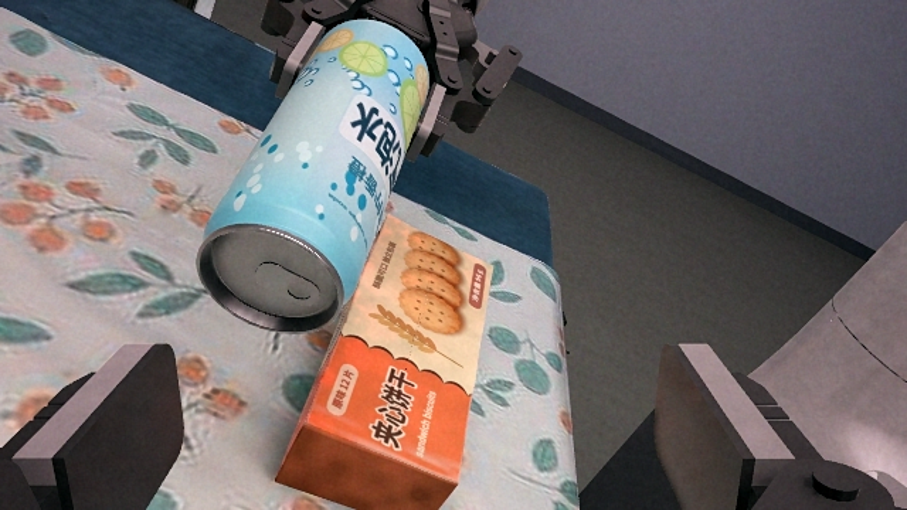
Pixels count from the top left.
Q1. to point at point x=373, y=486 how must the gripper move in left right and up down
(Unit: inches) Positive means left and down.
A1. [1.4, 6.5]

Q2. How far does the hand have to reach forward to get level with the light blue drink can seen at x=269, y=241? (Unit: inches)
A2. 4.2

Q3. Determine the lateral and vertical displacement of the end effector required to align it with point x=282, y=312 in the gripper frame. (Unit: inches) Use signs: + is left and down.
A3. [2.2, 1.5]

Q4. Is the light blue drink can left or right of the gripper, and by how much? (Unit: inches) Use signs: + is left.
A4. 2.1

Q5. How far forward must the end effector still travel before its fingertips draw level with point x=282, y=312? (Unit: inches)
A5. 4.8

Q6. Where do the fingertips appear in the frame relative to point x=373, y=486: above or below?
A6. above

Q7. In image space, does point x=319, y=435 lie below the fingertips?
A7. yes

